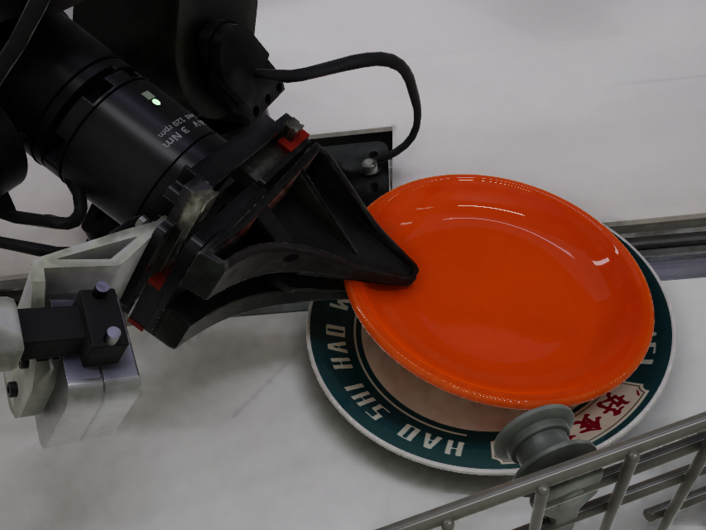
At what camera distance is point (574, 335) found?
0.995ft

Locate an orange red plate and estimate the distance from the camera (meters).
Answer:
[483, 306], 0.312 meters

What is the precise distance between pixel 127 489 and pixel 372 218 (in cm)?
17.3

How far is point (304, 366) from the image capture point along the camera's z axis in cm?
34.0

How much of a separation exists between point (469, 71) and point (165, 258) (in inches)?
14.19

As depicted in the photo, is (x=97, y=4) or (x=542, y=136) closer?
(x=97, y=4)

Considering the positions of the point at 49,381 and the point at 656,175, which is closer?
the point at 49,381

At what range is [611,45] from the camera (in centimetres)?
52.3

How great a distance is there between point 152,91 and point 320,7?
1.436 feet

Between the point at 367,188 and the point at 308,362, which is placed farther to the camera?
the point at 367,188

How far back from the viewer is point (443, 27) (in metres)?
0.587

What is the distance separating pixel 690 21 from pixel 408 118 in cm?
26.9

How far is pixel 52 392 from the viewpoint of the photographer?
21.1 cm

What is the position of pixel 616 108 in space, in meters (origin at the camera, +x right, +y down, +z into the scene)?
(0.192, -0.114, 0.456)

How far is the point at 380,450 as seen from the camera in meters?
0.299

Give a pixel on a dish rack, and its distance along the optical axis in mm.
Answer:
(550,452), 189 mm

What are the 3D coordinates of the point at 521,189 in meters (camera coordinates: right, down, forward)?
(0.096, -0.043, 0.358)

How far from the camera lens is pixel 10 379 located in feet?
0.745

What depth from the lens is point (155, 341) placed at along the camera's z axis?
0.368 m
